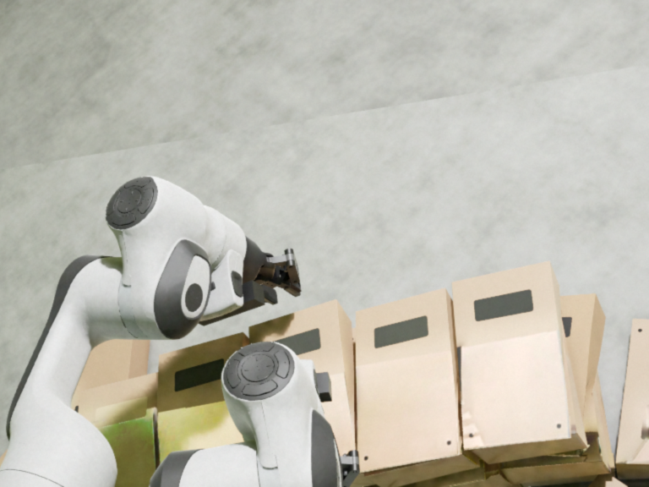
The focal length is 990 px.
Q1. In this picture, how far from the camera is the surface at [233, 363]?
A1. About 0.94 m

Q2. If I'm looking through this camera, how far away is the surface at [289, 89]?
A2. About 2.05 m

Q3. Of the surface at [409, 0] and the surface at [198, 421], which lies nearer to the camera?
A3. The surface at [198, 421]

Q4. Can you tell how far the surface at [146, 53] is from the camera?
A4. About 2.29 m

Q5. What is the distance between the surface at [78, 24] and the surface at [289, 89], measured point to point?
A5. About 0.71 m

